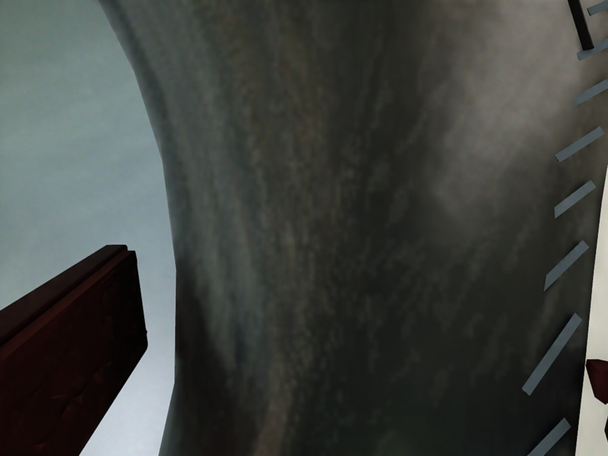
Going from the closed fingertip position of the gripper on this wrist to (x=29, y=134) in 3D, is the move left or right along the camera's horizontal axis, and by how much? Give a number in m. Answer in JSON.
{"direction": "left", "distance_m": 0.146}

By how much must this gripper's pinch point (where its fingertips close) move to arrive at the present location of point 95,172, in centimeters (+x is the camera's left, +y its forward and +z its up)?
(12.1, 15.6, 4.6)

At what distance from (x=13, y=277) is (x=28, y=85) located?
11.2cm

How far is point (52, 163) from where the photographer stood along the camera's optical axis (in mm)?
225

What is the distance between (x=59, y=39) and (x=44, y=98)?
0.031 meters

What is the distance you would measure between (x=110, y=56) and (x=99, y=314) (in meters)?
0.201

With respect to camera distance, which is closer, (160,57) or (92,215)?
(160,57)

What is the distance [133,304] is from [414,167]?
0.056 meters

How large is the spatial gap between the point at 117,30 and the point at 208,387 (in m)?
0.059

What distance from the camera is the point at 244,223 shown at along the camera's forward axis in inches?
1.84

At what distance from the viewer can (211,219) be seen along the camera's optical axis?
0.050 meters

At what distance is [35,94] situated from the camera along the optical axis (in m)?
0.209

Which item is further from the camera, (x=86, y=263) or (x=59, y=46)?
(x=59, y=46)

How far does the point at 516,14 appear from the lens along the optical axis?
1.92 inches

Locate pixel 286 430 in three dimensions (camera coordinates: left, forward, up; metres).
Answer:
(0.002, 0.038, -0.019)

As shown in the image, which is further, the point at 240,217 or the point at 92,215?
the point at 92,215

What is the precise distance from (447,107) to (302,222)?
0.022 m

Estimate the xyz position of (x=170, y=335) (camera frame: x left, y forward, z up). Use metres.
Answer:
(0.099, 0.298, -0.079)

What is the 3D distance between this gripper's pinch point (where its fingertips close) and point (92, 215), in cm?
20.9

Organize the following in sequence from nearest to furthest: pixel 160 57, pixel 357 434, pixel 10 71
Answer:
pixel 357 434 → pixel 160 57 → pixel 10 71

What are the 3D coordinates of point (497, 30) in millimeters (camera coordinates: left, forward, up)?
(-23, 49, 24)

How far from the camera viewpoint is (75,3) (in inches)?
7.95

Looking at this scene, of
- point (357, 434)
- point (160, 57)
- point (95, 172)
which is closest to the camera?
point (357, 434)

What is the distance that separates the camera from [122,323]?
69 mm

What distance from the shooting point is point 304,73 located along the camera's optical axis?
48 mm

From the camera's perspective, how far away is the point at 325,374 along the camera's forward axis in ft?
0.128

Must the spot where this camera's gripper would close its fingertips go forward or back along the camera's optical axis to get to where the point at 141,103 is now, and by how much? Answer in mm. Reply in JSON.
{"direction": "forward", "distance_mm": 152}
